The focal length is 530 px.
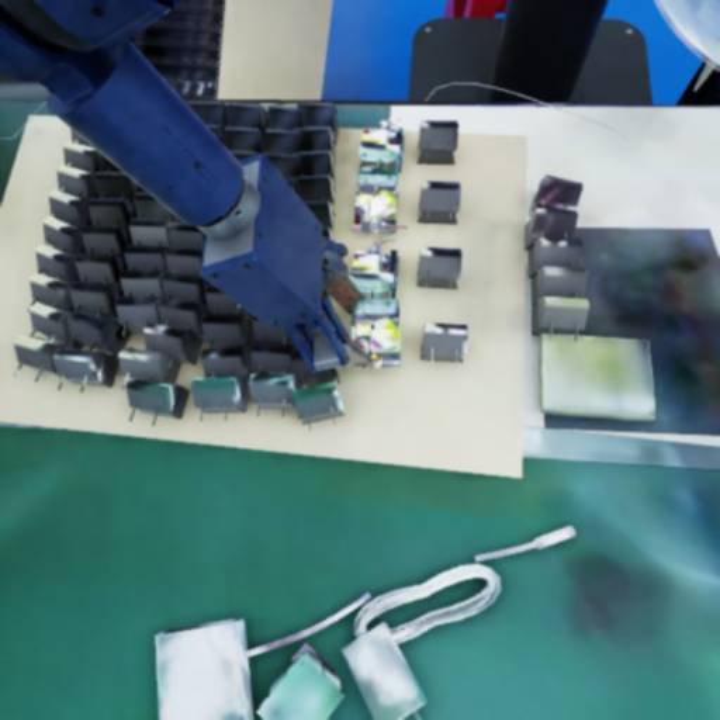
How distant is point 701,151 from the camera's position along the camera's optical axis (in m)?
0.58

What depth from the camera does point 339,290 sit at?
18.02 inches

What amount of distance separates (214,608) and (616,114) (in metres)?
0.67

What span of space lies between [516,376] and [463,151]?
0.878ft

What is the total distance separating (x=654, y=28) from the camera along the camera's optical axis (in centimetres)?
160.2

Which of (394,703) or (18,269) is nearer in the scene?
(394,703)

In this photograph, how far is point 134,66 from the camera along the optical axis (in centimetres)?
23.3

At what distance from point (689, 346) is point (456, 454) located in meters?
0.25

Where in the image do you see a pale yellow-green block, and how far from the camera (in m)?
(585, 369), 0.488 m

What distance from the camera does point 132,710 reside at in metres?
0.45

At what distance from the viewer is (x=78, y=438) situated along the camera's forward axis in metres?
0.53

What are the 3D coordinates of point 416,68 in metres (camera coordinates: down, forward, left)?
(-0.618, 1.122, -0.121)

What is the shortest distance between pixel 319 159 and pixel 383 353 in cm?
22.2

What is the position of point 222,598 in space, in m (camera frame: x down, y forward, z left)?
(0.211, 0.469, 0.121)

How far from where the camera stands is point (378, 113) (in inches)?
24.72

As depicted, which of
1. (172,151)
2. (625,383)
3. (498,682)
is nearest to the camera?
(172,151)

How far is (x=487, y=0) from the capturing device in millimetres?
1206

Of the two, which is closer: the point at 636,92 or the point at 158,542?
the point at 158,542
